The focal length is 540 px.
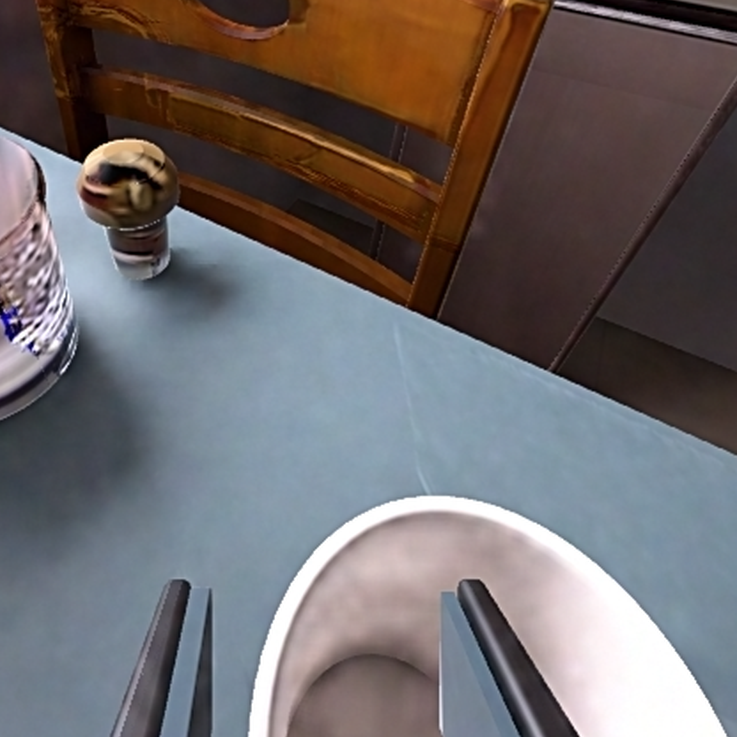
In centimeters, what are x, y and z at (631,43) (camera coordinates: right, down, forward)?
(29.4, -38.3, 58.7)

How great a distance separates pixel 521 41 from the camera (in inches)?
10.45

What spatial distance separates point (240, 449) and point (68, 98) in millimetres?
395

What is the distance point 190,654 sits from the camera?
0.079 metres

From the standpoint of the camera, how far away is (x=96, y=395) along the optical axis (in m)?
0.254

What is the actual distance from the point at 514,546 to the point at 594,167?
2.346ft

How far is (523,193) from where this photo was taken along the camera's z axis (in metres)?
0.792

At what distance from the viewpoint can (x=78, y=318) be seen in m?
0.271

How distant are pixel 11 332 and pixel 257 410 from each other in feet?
0.374

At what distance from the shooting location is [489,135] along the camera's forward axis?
0.311 m

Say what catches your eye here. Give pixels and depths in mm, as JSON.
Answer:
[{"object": "wooden chair", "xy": [406, 20], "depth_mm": 295}]

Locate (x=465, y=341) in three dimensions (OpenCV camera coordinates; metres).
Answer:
(0.045, -0.027, 0.309)

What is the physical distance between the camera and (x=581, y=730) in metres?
0.161

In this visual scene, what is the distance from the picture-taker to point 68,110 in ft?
1.403
